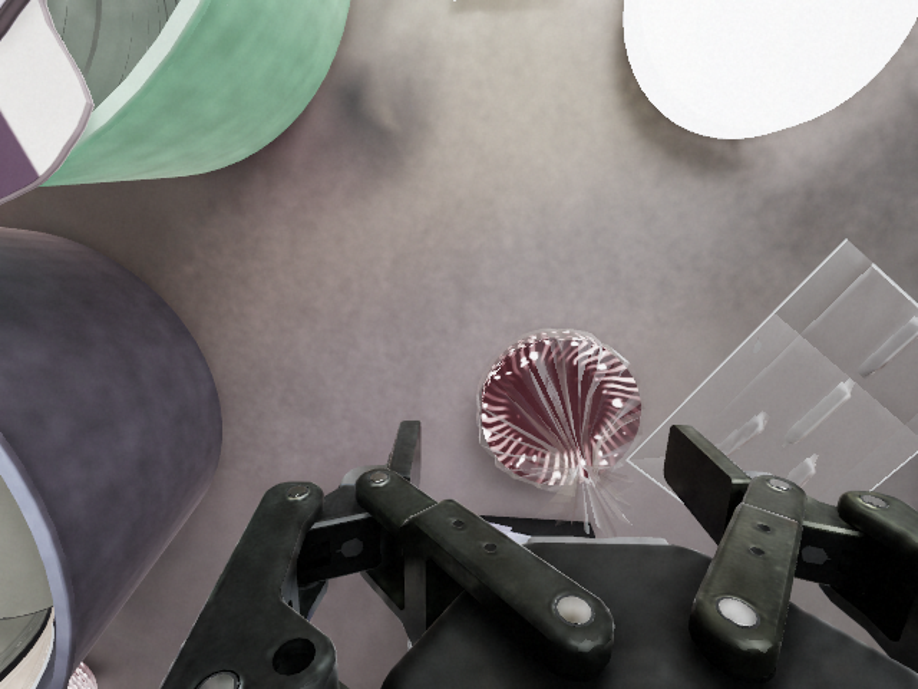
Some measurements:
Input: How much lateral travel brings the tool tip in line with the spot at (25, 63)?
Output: Left by 22.2 cm.
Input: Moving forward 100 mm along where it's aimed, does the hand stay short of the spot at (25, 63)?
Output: No.
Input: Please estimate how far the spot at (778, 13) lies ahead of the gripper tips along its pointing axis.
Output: 24.1 cm.
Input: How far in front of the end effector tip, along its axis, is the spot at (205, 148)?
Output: 20.5 cm.
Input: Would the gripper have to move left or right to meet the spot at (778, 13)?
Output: Right.
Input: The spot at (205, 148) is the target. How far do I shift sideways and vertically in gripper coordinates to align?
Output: Left by 22.2 cm; up by 13.5 cm.
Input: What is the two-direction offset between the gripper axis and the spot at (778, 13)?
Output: Right by 21.9 cm; up by 23.9 cm.
